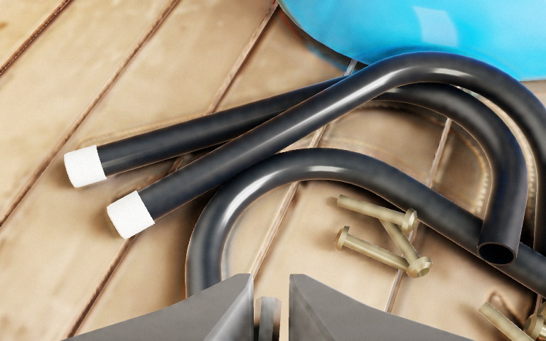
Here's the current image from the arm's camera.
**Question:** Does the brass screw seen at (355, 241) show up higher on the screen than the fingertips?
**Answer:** Yes.

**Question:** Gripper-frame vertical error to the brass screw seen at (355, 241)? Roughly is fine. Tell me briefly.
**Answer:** It's 0.04 m down.

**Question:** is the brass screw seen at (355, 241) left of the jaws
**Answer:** No

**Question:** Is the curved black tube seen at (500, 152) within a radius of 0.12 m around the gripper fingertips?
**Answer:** No

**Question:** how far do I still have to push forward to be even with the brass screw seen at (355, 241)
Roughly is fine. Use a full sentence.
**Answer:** The fingertips would come level with the brass screw seen at (355, 241) after a forward move of 0.11 m.

